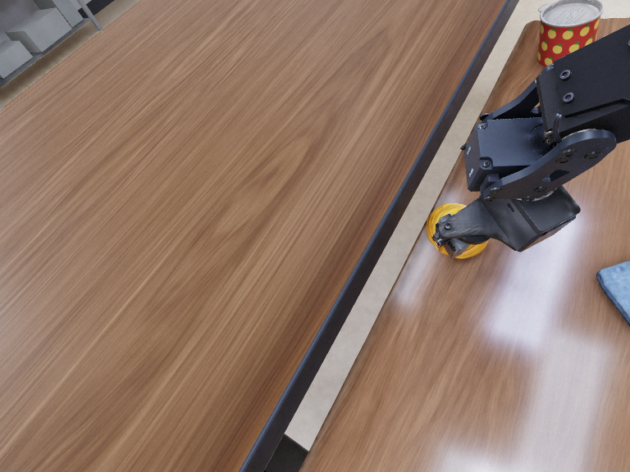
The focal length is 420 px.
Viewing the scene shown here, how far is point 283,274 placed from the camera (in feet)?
1.012

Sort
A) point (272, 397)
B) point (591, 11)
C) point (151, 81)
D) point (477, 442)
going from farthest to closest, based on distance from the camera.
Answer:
point (151, 81) → point (591, 11) → point (477, 442) → point (272, 397)

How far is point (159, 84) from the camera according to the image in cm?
58.0

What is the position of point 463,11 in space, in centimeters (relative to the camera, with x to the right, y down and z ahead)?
(16.2, -24.5, 45.8)

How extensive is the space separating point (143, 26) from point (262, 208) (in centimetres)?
59.4

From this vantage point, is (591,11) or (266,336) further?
(591,11)

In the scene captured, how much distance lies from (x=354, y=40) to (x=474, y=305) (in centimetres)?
32.9

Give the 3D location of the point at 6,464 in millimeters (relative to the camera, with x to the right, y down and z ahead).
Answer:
(-206, 153, 280)

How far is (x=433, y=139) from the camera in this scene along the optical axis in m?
0.355

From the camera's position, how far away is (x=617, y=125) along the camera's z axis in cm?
17.5

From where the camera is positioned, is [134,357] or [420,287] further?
[420,287]

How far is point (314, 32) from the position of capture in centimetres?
53.6

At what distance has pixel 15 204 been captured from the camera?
49.5 centimetres

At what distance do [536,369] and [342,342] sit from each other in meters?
0.789

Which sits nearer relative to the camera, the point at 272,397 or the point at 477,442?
the point at 272,397

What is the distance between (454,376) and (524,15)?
1887 mm

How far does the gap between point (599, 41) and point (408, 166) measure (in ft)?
0.564

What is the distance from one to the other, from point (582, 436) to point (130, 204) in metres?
0.427

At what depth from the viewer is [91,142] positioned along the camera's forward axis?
53.4 cm

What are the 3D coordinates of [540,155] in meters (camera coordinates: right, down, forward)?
(0.116, -0.042, 0.216)

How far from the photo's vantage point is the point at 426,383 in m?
0.336

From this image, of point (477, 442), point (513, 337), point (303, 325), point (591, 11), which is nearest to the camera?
point (303, 325)

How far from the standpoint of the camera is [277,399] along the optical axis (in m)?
0.251
